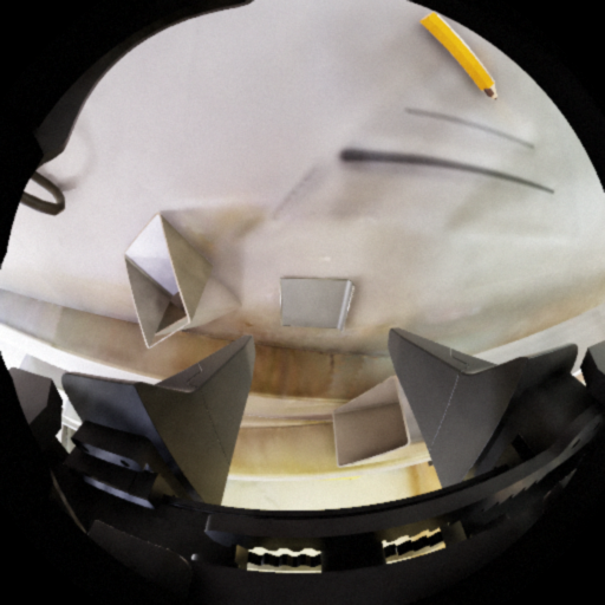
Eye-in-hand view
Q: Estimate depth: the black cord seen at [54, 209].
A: Its depth is about 0.079 meters.
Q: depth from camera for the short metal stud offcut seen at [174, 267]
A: Its depth is about 0.111 meters.
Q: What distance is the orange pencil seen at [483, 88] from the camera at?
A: About 0.061 meters.
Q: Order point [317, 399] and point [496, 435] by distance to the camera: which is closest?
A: Looks like point [496, 435].
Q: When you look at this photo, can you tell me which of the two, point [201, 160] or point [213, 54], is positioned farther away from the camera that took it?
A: Point [201, 160] is the farther one.
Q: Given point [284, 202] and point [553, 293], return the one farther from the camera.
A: Point [553, 293] is more distant.
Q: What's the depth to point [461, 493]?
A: That's 0.025 meters.
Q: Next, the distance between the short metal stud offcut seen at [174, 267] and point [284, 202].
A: It comes to 0.063 meters.
